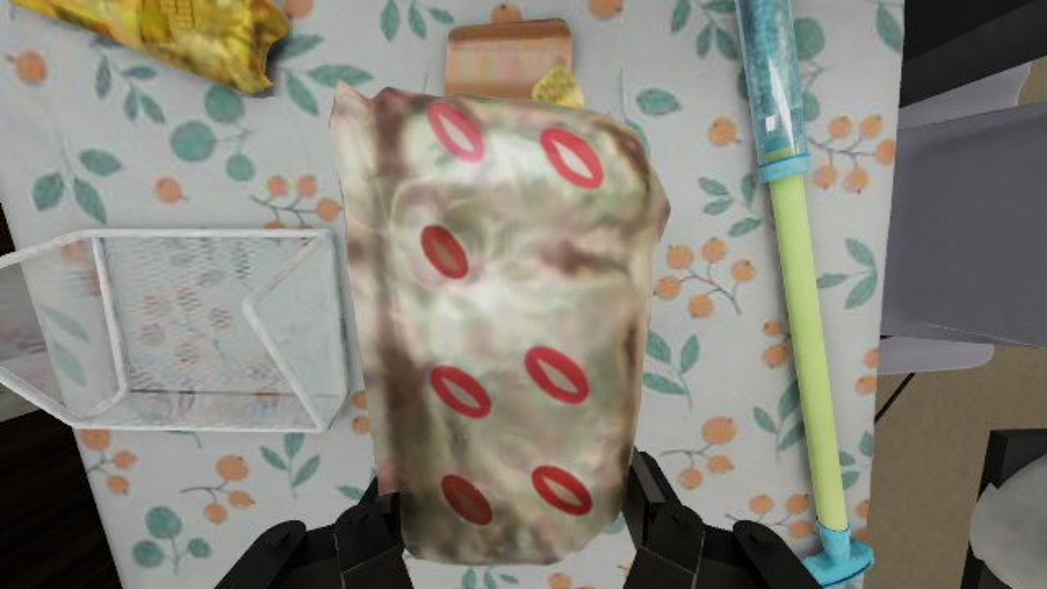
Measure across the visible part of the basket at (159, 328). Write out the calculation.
Real span ~ 15.7 cm
Edges: (175, 229), (175, 430)
Apparent span = 430 - 229 = 201 px
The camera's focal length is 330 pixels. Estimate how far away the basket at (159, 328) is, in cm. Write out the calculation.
Distance = focal length * real span / apparent span = 330 * 15.7 / 201 = 25.8 cm
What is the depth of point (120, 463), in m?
0.31
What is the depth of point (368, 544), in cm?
8.7
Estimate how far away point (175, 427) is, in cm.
25.7
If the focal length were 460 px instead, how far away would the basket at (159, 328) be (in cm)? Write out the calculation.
Distance = focal length * real span / apparent span = 460 * 15.7 / 201 = 35.9 cm
